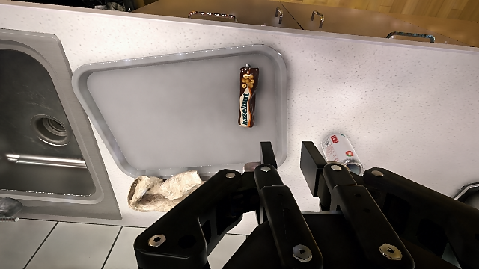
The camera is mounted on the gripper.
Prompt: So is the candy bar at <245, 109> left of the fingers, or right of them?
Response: It's left for the candy bar at <245, 109>.

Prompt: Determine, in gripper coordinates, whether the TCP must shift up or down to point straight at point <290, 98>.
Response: It's down.

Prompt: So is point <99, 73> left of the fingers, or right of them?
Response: It's left for point <99, 73>.

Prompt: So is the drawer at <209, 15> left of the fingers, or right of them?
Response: It's left for the drawer at <209, 15>.

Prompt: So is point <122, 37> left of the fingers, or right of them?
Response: It's left for point <122, 37>.

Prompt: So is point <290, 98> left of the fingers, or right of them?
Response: It's right for point <290, 98>.

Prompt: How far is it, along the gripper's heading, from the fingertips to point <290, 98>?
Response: That'd be 0.320 m.

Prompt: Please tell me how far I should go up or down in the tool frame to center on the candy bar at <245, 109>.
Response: Go 0.046 m down.

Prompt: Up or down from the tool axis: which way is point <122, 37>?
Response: Move the gripper up.

